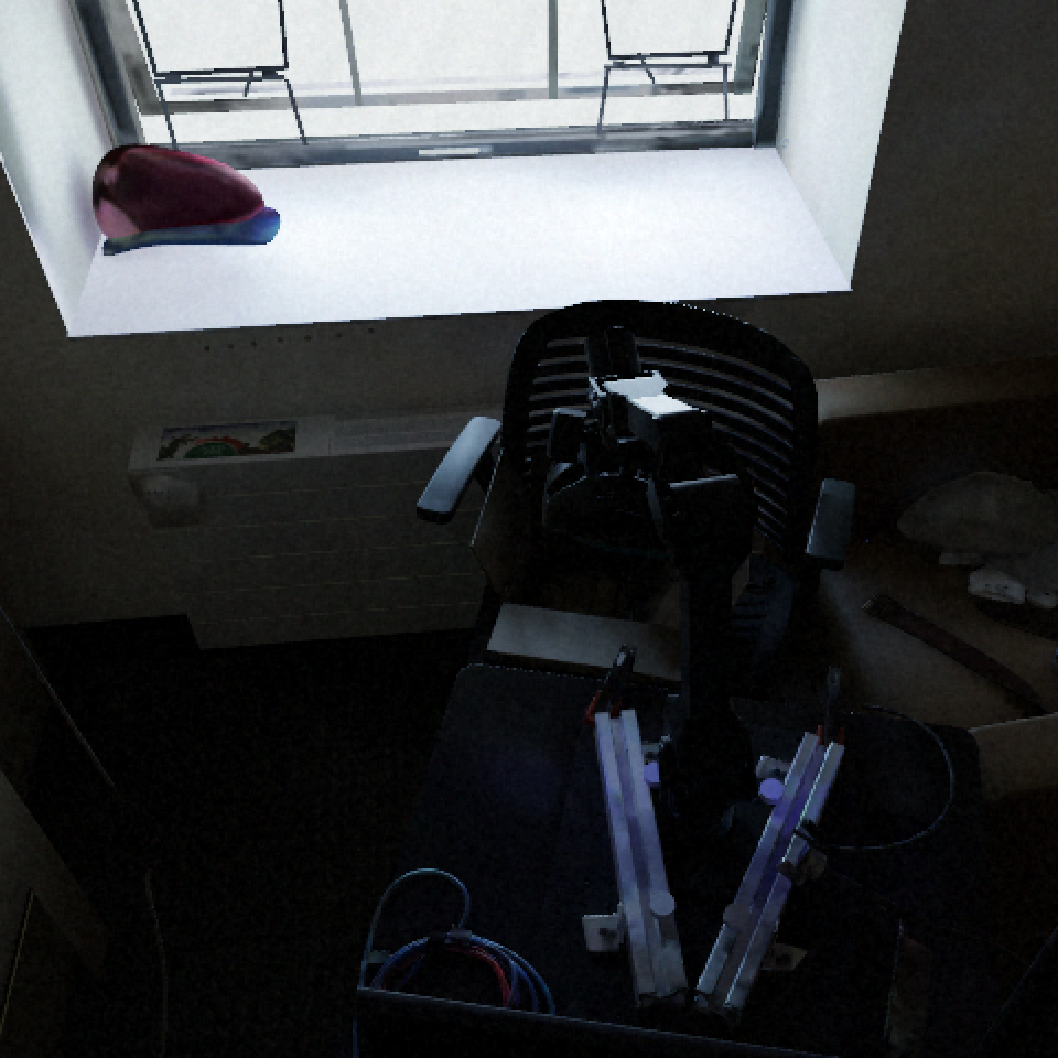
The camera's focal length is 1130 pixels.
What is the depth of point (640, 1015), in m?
1.04
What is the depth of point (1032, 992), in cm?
84.4
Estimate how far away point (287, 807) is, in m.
2.03
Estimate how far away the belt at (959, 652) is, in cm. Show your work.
Real span ≈ 30.2 cm
Endpoints: (868, 598), (1048, 705)
Span in the image = √((1048 − 868)² + (705 − 598)²) = 209 px
Distance from the camera = focal length × real span ÷ span in the image = 1130 × 30.2 ÷ 209 = 163.3 cm
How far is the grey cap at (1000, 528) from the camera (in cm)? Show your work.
Real span ≈ 13.8 cm
Endpoints: (987, 563), (1018, 482)
Span in the image = √((1018 − 987)² + (563 − 482)²) = 87 px
Distance from the camera = focal length × real span ÷ span in the image = 1130 × 13.8 ÷ 87 = 179.2 cm
